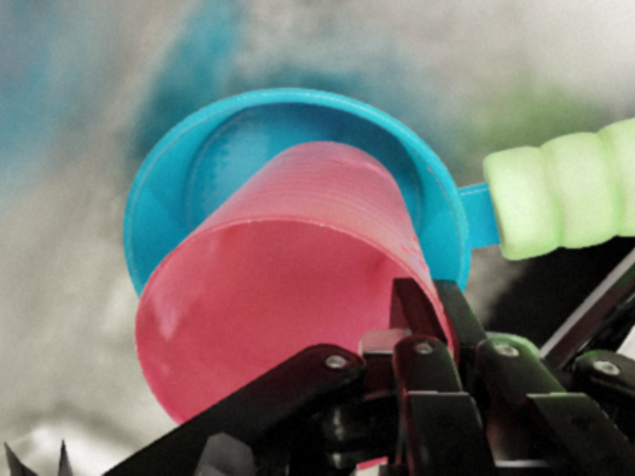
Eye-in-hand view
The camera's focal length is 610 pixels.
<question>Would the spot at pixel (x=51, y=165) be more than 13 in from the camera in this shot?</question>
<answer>No</answer>
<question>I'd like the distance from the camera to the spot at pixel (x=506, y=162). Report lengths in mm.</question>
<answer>191 mm or so.</answer>
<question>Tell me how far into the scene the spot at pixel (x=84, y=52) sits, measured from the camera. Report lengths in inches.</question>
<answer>6.4 in, roughly.</answer>
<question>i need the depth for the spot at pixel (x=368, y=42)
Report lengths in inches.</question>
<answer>It's roughly 8.6 in from the lens.</answer>
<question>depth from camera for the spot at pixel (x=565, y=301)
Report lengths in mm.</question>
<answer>Estimated at 258 mm.</answer>
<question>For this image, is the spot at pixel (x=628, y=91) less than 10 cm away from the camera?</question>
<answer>No</answer>
